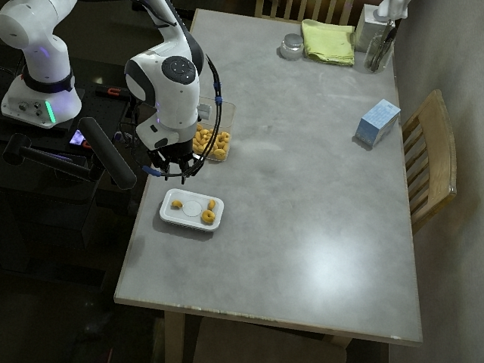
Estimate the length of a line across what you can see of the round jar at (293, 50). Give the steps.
True span ≈ 7.8 cm
Edges: (280, 48), (302, 52)
Span in pixels = √((302 − 280)² + (52 − 48)²) = 22 px
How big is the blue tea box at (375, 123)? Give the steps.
True span ≈ 14.8 cm
Edges: (360, 139), (393, 105)
Span in pixels = √((393 − 360)² + (139 − 105)²) = 47 px
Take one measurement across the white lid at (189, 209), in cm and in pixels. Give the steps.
True span ≈ 16.1 cm
Edges: (162, 203), (221, 217)
Span in pixels = √((221 − 162)² + (217 − 203)²) = 61 px
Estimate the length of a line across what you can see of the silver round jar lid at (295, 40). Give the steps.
True span ≈ 6.9 cm
Edges: (283, 40), (303, 40)
Span in pixels = 303 − 283 = 20 px
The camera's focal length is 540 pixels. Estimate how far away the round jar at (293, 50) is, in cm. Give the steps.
Depth = focal length × true span / span in pixels = 540 × 7.8 / 22 = 191.5 cm
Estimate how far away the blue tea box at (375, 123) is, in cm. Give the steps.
Depth = focal length × true span / span in pixels = 540 × 14.8 / 47 = 170.0 cm
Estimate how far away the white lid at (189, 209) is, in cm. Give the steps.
Depth = focal length × true span / span in pixels = 540 × 16.1 / 61 = 142.5 cm
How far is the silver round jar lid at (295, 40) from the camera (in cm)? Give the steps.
Depth = focal length × true span / span in pixels = 540 × 6.9 / 20 = 186.3 cm
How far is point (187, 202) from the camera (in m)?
1.461
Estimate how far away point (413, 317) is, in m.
1.356
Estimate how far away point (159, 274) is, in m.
1.356
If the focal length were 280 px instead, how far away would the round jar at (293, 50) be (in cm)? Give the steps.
Depth = focal length × true span / span in pixels = 280 × 7.8 / 22 = 99.3 cm
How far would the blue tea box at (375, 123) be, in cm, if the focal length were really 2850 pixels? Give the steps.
Depth = focal length × true span / span in pixels = 2850 × 14.8 / 47 = 897.4 cm
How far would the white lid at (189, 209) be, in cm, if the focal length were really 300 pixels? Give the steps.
Depth = focal length × true span / span in pixels = 300 × 16.1 / 61 = 79.2 cm
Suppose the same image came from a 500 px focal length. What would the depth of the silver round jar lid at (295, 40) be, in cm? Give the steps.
Depth = focal length × true span / span in pixels = 500 × 6.9 / 20 = 172.5 cm
